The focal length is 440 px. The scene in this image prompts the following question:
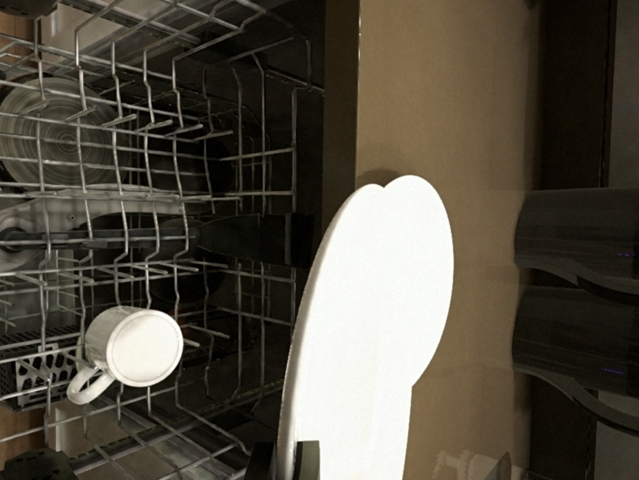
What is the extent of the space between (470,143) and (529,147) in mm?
268

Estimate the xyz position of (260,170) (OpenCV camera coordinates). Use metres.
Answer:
(-0.175, -0.207, 1.317)

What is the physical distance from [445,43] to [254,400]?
1.834 feet

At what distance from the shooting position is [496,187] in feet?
2.178

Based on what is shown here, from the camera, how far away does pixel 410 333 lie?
0.303m

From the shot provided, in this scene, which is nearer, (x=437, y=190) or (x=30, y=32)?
(x=437, y=190)

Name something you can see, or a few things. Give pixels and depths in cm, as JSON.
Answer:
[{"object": "white mug", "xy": [137, 351], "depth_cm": 47.5}, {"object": "dark container", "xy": [559, 220], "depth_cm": 70.4}]

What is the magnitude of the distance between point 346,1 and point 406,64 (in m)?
0.092

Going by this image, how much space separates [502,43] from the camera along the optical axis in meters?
0.657

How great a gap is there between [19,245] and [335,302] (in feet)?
1.399

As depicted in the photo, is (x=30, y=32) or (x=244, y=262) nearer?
(x=30, y=32)

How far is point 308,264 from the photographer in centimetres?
57.0

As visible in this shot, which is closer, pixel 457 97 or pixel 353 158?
pixel 353 158

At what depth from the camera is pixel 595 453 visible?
82.8cm

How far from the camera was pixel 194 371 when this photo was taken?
2.901 feet

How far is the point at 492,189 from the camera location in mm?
651

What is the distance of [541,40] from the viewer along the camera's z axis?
0.814 metres

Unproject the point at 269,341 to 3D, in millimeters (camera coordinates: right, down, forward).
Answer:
(-125, 251, 1108)
